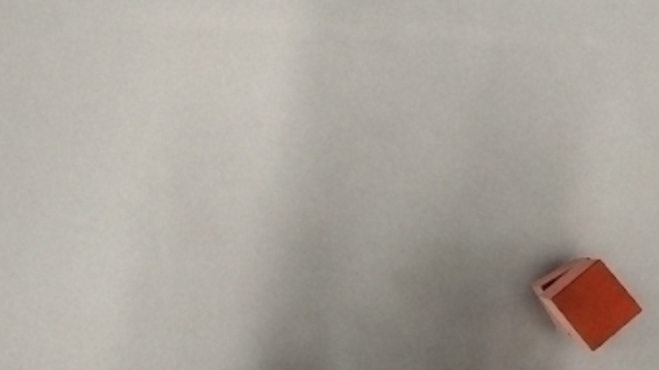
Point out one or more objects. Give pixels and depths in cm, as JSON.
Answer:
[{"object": "red cube", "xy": [601, 312], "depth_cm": 18.5}]

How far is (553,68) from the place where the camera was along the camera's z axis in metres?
0.254

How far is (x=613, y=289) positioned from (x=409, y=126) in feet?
0.412

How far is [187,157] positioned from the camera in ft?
0.945

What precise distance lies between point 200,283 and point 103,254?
5.2 cm

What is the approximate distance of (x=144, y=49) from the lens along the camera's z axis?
303 mm

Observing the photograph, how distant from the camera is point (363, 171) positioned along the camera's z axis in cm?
26.7

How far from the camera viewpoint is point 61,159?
0.302 metres

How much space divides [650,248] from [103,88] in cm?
29.1

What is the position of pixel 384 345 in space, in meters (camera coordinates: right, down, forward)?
(0.030, 0.077, 0.252)

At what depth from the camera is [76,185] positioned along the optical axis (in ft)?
0.978

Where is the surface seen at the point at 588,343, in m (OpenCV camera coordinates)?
(0.100, 0.061, 0.185)

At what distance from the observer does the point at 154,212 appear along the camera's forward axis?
0.287 metres

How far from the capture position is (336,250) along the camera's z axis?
26.4 cm
